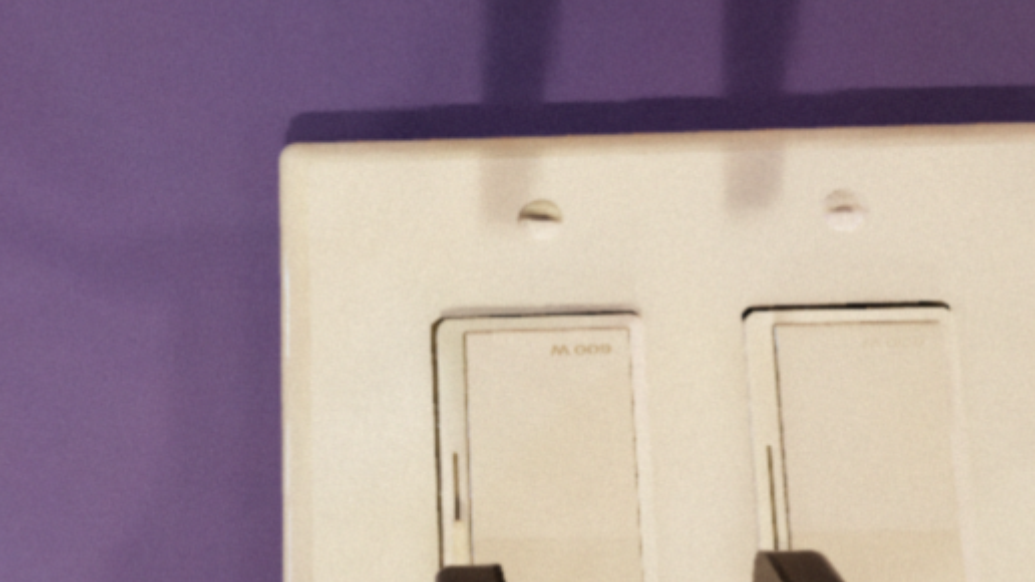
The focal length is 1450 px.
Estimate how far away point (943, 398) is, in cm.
21.2
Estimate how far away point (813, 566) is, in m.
0.15
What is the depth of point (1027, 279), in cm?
21.7
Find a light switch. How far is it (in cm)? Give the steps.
Location: (566, 564)
Opposite edges: (471, 547), (639, 536)
Span in the image = √((639 - 471)² + (547 - 536)²) = 168 px
Physical span ≈ 2.4 cm
Depth = focal length · physical span / span in the image = 1450 · 2.4 / 168 = 20.7 cm
